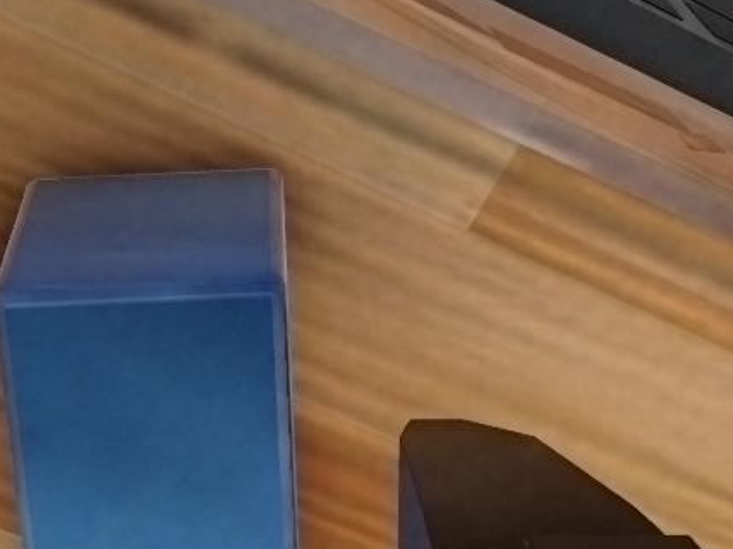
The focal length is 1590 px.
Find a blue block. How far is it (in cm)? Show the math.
Location: (169, 501)
Edge pixels: (6, 427), (293, 414)
Apparent span = sqrt((293 - 6)**2 + (427 - 414)**2) = 287 px
Actual span ~ 2.8 cm
Distance from the camera = focal length * actual span / apparent span = 1590 * 2.8 / 287 = 15.5 cm
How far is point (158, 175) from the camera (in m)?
0.175
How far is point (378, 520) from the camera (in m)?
0.196
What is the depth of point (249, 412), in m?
0.156
